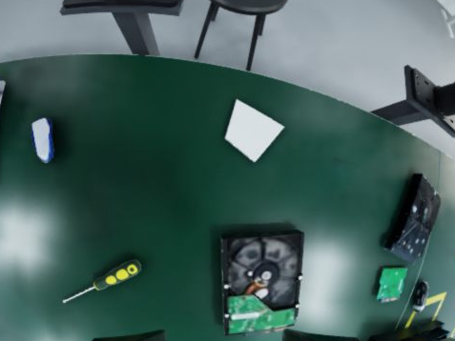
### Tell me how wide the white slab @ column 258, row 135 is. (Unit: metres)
0.056 metres

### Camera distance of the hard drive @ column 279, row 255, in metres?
0.255 metres

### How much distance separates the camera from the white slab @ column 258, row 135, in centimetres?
26.4 centimetres

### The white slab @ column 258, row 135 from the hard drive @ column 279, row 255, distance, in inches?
5.8 inches

